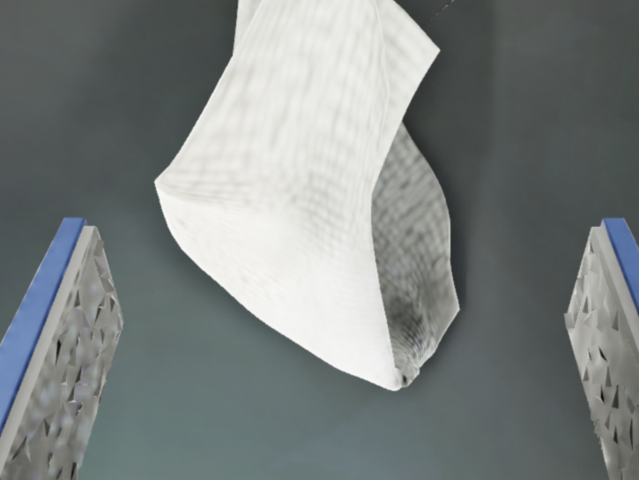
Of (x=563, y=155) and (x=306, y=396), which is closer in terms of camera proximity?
(x=563, y=155)

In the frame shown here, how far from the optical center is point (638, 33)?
10.22 inches

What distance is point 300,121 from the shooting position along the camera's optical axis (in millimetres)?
198

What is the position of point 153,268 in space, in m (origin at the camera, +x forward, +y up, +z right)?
(0.282, -0.010, -0.060)

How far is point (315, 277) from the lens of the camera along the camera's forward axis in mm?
214

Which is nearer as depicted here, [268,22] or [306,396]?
[268,22]

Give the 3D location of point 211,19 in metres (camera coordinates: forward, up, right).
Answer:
(0.269, 0.077, -0.038)

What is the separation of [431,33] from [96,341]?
0.177m

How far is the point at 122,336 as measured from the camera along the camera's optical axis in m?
0.287

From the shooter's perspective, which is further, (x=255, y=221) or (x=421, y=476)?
(x=421, y=476)

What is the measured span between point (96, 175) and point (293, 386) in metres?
0.105

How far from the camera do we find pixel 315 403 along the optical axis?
28.9 centimetres

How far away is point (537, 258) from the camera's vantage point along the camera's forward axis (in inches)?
10.79

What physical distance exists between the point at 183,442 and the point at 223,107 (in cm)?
14.6

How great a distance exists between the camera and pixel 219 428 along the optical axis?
292mm

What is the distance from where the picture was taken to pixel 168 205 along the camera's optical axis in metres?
0.233

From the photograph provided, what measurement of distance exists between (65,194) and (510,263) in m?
0.162
